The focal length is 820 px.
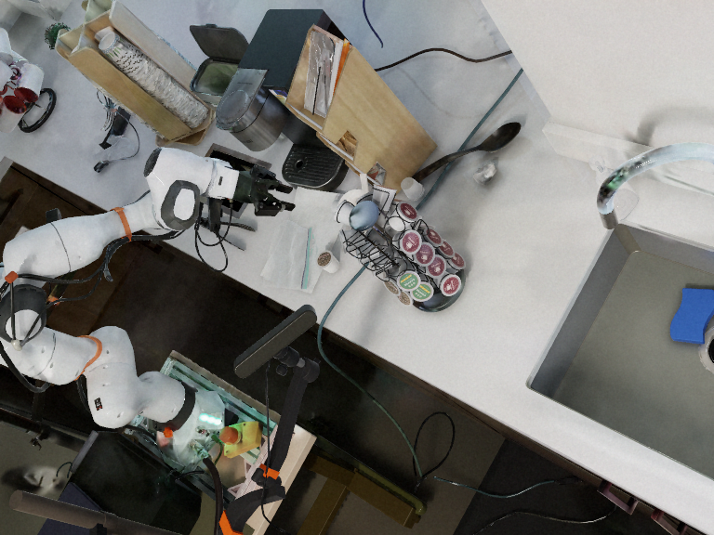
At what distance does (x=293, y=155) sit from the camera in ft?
7.451

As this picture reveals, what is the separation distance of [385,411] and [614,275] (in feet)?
2.604

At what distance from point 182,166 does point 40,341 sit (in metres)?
0.474

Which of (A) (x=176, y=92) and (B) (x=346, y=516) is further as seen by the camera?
(B) (x=346, y=516)

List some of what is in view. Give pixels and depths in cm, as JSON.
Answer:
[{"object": "black spoon", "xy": [505, 136], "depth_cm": 195.6}, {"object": "wooden condiment organizer", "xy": [405, 150], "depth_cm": 200.7}, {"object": "wooden cup dispenser", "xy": [84, 37], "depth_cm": 230.4}, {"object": "coffee maker drip tray", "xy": [298, 165], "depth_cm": 224.2}]

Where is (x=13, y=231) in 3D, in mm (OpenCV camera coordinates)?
(-1405, -146, 3367)

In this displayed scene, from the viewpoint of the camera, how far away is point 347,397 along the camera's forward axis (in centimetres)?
295.9

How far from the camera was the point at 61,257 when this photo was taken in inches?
65.17

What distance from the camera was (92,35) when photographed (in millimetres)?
2336

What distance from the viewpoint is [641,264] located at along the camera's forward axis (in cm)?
183.0

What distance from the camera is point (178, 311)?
362.4 centimetres

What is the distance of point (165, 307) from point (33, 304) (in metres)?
2.077

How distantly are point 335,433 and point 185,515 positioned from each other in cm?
93.3

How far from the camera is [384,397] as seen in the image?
2.877 m

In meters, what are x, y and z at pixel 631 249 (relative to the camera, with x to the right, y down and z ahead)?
(0.614, -0.041, 1.840)

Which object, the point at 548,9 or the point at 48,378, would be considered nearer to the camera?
the point at 548,9

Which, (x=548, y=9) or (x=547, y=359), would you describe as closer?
(x=548, y=9)

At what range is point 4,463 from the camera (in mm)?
3034
